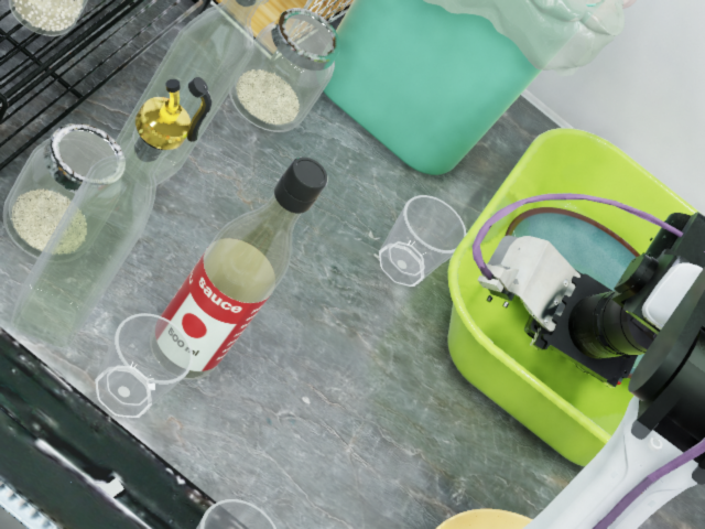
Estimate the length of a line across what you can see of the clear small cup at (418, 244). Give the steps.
Actual size: about 8.8 cm
Edges: (394, 281), (446, 203)
Apparent size = sqrt((446 - 394)^2 + (281 - 203)^2) = 94 px
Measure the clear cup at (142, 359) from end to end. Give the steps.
Actual size: about 8.6 cm
Edges: (100, 402), (176, 326)
Apparent size = sqrt((176 - 100)^2 + (402 - 326)^2) = 107 px
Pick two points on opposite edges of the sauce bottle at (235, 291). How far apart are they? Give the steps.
Actual size: about 6.2 cm
Edges: (197, 263), (259, 309)
Apparent size = sqrt((259 - 197)^2 + (309 - 263)^2) = 77 px
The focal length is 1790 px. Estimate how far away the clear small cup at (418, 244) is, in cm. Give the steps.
Depth = focal length * actual size / apparent size = 1790 * 8.8 / 94 = 167.6 cm
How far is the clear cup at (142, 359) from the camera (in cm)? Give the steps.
Depth = focal length * actual size / apparent size = 1790 * 8.6 / 107 = 143.9 cm
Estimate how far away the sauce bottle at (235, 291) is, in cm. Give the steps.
Depth = focal length * actual size / apparent size = 1790 * 6.2 / 77 = 144.1 cm
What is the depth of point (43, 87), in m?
1.594
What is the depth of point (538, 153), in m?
1.779
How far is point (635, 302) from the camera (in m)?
1.427
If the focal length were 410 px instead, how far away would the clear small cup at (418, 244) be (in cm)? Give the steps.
Depth = focal length * actual size / apparent size = 410 * 8.8 / 94 = 38.4 cm
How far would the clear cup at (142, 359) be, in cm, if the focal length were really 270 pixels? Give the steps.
Depth = focal length * actual size / apparent size = 270 * 8.6 / 107 = 21.7 cm
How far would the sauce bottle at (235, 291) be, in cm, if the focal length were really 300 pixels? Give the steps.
Depth = focal length * actual size / apparent size = 300 * 6.2 / 77 = 24.2 cm
